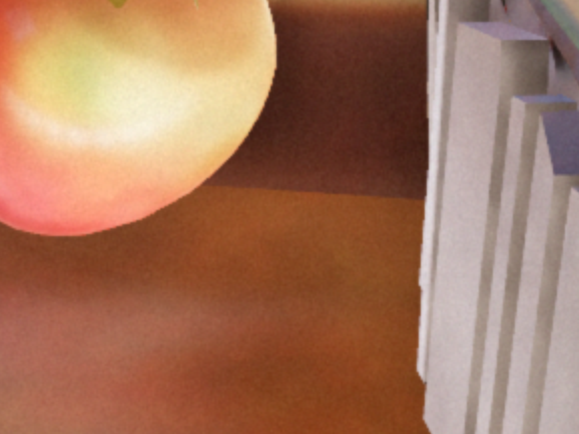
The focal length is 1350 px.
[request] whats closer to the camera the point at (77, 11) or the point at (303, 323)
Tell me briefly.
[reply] The closer one is the point at (77, 11).
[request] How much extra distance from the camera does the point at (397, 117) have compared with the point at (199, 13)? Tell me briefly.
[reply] The point at (397, 117) sits 1.0 in further back.
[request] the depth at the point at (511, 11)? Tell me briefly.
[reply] That's 2.5 in.
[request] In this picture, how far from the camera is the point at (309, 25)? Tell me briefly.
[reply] Maybe 4.1 in.
